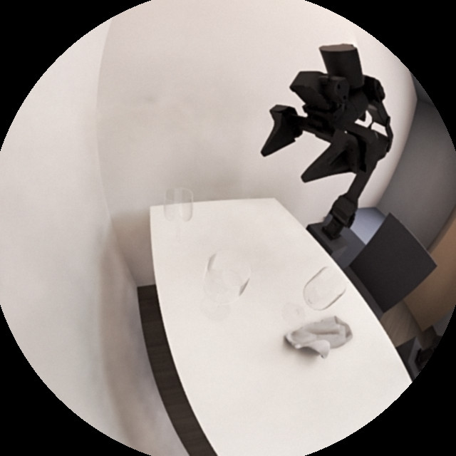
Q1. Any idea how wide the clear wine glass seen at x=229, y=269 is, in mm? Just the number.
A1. 52

